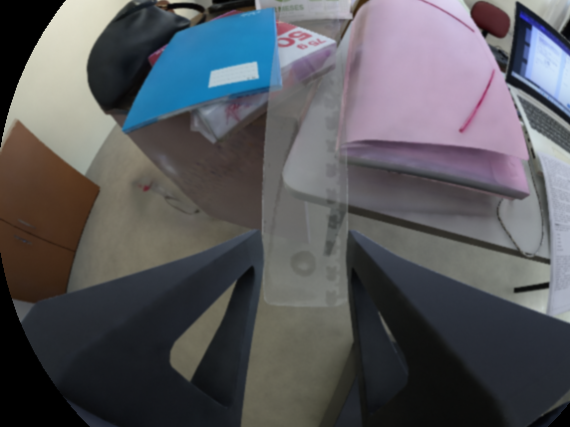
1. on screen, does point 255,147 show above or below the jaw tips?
above
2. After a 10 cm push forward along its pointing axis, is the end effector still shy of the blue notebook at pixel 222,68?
yes
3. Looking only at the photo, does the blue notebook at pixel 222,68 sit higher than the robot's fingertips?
yes
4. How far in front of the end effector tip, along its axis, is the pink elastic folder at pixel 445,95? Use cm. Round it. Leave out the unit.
14
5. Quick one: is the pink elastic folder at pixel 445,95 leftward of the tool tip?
no
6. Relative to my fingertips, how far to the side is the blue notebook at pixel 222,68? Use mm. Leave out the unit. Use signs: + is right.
-109
